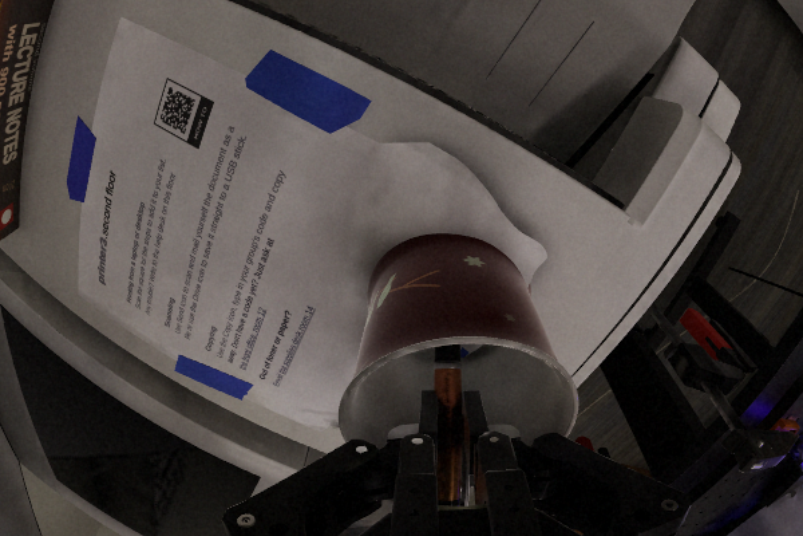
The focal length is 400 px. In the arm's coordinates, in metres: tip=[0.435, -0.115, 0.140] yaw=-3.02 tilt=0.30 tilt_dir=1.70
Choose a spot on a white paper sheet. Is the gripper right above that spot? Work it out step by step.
White paper sheet: pixel (208, 173)
Going straight down, the gripper lands at: (446, 342)
Gap right in the image: about -0.132 m
Gap up in the image: about 0.092 m
Image right, in the arm's axes = (cos(yaw), sin(yaw)) = (cos(-3.02), sin(-3.02)) = (-0.993, -0.121)
Image up, in the arm's axes = (-sin(yaw), cos(yaw)) = (0.121, -0.993)
Move = gap right * image right + gap up * image up = -0.132 * (-0.993, -0.121) + 0.092 * (0.121, -0.993) = (0.142, -0.075) m
New position = tip + move = (0.435, -0.115) + (0.142, -0.075) = (0.577, -0.190) m
Length of the move = sqrt(0.142^2 + (-0.075)^2) = 0.161 m
Lined up (within 0.02 m)? 0.161 >= 0.02, so no
